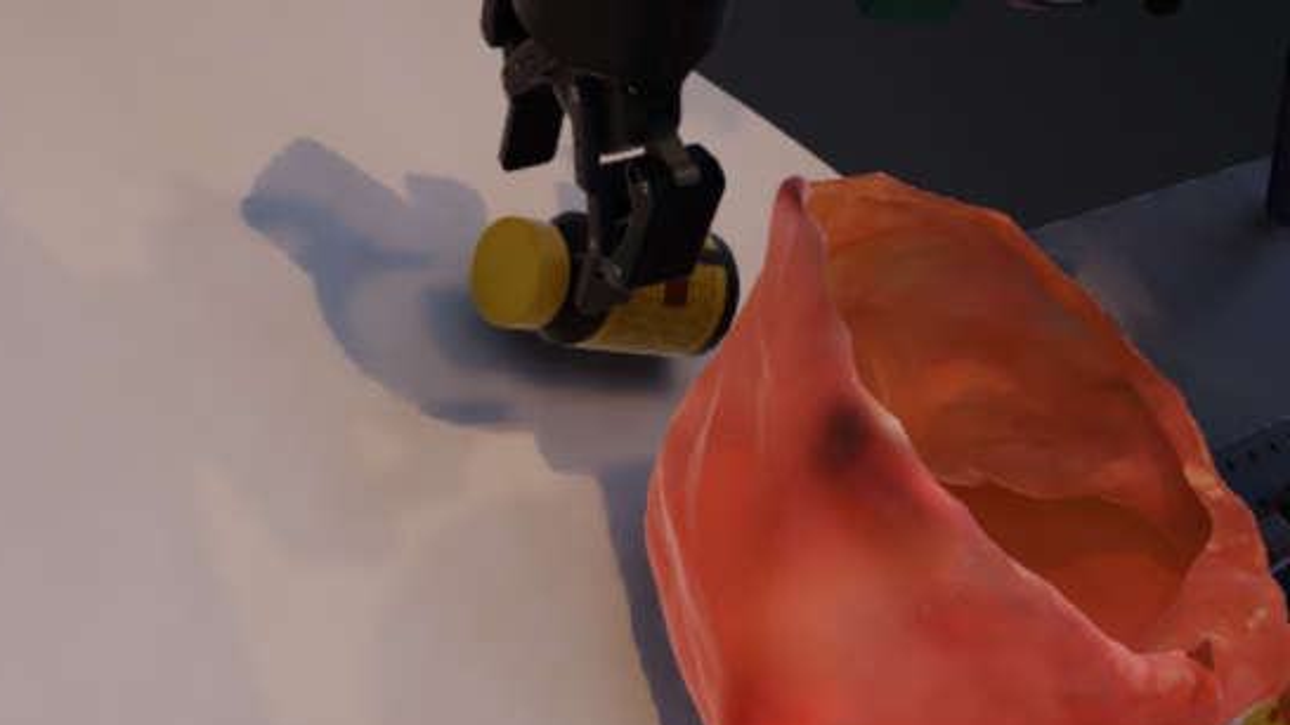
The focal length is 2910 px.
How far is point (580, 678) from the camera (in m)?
1.016
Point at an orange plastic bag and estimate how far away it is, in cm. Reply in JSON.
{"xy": [920, 442], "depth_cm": 110.1}
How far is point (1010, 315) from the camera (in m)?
1.077
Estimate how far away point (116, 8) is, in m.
1.117
